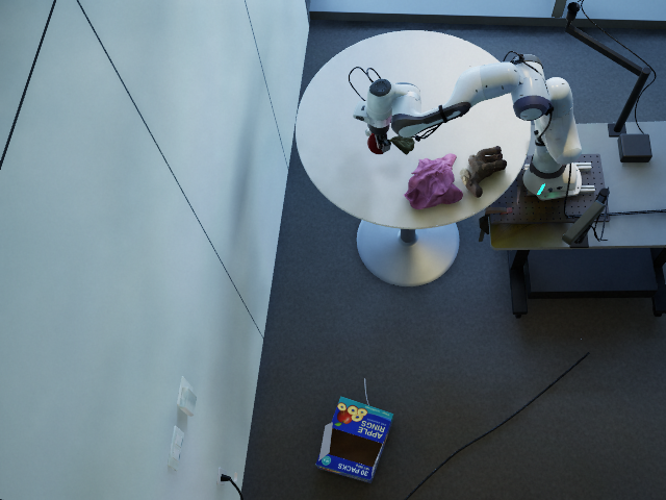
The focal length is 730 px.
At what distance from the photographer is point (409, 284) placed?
3756mm

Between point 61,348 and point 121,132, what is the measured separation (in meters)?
0.551

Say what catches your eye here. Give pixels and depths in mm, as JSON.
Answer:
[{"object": "brown plush toy", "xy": [477, 164], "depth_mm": 2716}, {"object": "blue carton", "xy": [360, 424], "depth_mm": 3361}, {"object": "pink cloth", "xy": [424, 188], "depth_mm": 2685}]

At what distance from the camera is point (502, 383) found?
11.541 feet

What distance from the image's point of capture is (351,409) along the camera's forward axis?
3.392 meters

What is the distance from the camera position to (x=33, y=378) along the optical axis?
143.9 cm

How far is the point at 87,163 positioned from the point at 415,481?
92.17 inches

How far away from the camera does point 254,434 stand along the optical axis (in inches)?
138.01

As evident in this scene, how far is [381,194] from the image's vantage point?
275.5 centimetres

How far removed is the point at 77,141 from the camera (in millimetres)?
1560

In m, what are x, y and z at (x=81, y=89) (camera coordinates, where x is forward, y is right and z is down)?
(1.564, -0.538, -0.344)

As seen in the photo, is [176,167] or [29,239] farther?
[176,167]

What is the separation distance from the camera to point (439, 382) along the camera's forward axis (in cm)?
354.2

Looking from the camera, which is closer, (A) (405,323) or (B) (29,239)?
(B) (29,239)

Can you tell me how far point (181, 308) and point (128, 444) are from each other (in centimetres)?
51.0

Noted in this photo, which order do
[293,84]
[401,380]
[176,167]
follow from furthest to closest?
[293,84] > [401,380] > [176,167]

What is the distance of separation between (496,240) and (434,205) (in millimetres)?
342

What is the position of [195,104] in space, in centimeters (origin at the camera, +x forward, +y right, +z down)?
(234.9, -44.3, -46.7)
